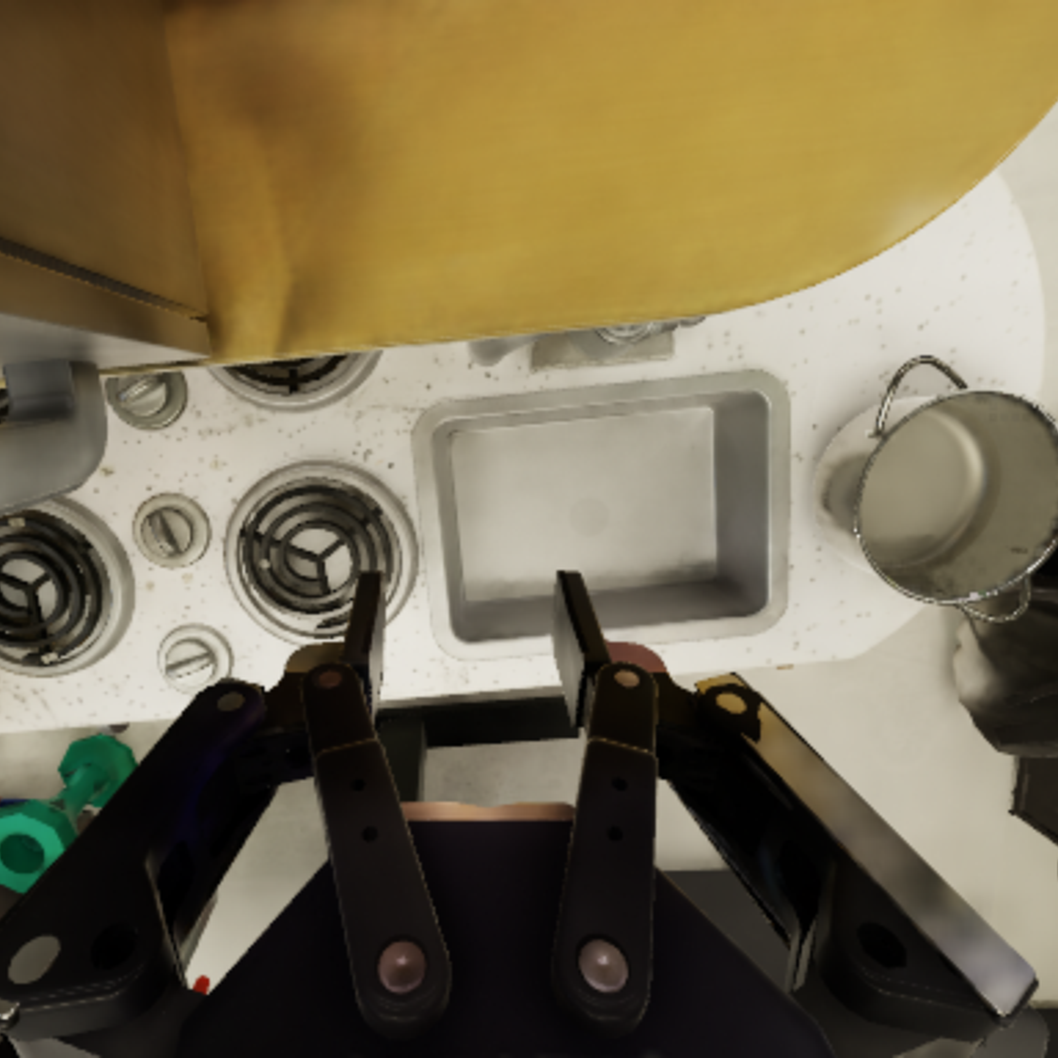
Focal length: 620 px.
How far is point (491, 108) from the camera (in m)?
0.16
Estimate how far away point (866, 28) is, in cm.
15.9
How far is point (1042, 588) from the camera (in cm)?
93.8
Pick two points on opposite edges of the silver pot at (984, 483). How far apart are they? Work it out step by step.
Physical size ≈ 13.0 cm
Edges: (895, 591), (997, 388)
Size in pixels = √((997 − 895)² + (591 − 388)²) = 227 px
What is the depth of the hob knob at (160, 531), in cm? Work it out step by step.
Physical size ≈ 3.6 cm
Edges: (140, 531), (192, 531)
Size in pixels = 192 − 140 = 52 px
Distance = focal length × physical size / size in pixels = 620 × 3.6 / 52 = 42.9 cm
